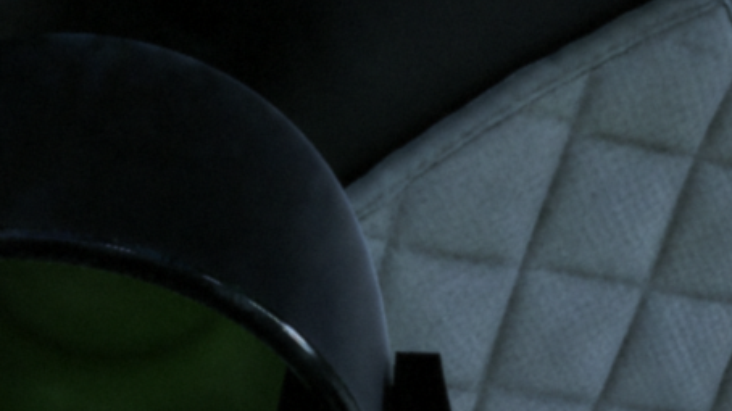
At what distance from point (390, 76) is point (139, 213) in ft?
0.586

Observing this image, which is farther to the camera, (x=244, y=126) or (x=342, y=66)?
(x=342, y=66)

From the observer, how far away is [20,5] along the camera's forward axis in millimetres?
225

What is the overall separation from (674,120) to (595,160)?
3.1 cm

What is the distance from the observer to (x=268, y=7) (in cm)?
23.9

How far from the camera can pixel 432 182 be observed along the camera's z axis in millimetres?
261

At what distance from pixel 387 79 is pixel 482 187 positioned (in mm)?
49

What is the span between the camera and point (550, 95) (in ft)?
0.850

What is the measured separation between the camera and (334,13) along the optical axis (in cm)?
24.3

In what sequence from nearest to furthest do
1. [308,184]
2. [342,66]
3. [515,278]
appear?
[308,184] < [342,66] < [515,278]

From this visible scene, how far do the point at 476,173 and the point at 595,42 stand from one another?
0.191ft

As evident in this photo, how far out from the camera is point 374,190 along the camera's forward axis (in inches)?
10.07

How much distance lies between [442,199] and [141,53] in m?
0.154

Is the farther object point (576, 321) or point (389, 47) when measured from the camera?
point (576, 321)

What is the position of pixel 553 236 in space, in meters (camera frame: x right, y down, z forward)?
(0.068, 0.011, 0.278)

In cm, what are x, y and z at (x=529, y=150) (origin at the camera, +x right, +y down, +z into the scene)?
(5.6, -1.9, 26.3)

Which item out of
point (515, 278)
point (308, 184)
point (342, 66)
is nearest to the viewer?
point (308, 184)

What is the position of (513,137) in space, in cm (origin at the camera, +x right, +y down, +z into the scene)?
(5.0, -2.3, 26.0)

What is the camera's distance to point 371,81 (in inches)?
9.98

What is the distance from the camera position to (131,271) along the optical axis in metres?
0.079

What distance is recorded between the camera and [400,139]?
26.3 cm

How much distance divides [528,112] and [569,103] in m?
0.015
